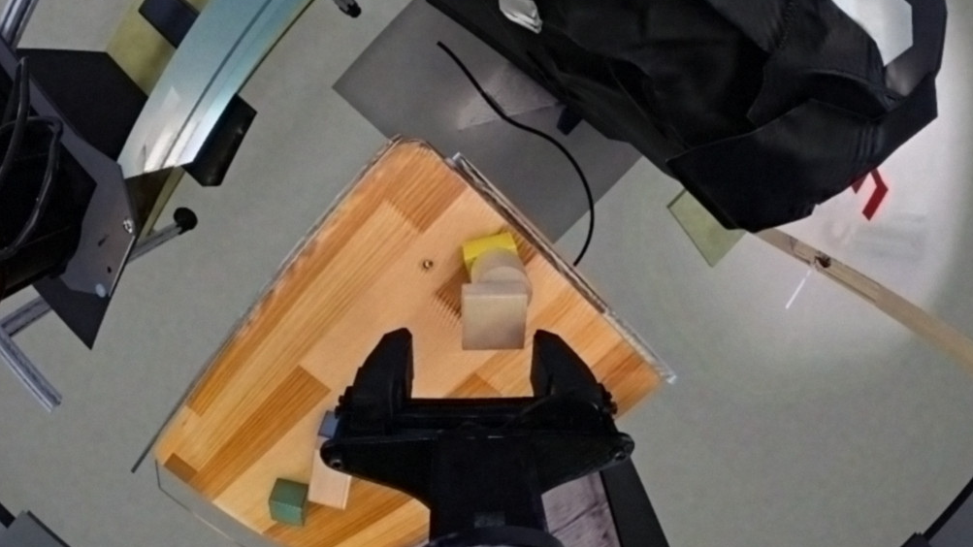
Question: What's the minimum gripper opening that fits around the natural wood block at pixel (504, 312), in centimeters? Roughly is fine. Use a full sentence.
Answer: The natural wood block at pixel (504, 312) is roughly 3 centimeters across.

Question: For this image, determine the depth of the natural wood block at pixel (504, 312). I need it in centimeters. Roughly is fine. Use a full sentence.
Answer: The estimated depth of the natural wood block at pixel (504, 312) from the camera is 20 centimeters.

Question: How far apart, point to point, are the natural wood block at pixel (504, 312) and the wooden cylinder at pixel (509, 267), in centimeters? Roughly is fine. Use a full sentence.
Answer: The segment joining the natural wood block at pixel (504, 312) and the wooden cylinder at pixel (509, 267) has a length of 2 centimeters.

